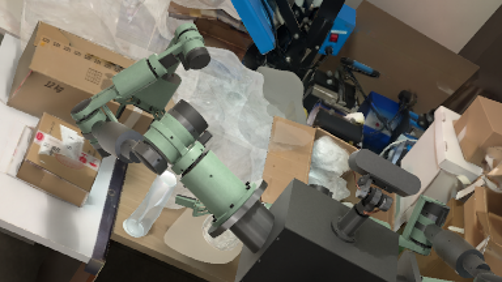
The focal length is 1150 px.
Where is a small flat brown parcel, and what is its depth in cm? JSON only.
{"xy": [52, 171], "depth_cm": 291.4}
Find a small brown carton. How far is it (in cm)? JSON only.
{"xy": [484, 129], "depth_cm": 322.0}
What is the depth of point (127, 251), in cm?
416.6
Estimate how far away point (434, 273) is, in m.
3.16
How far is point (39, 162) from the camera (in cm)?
291.0
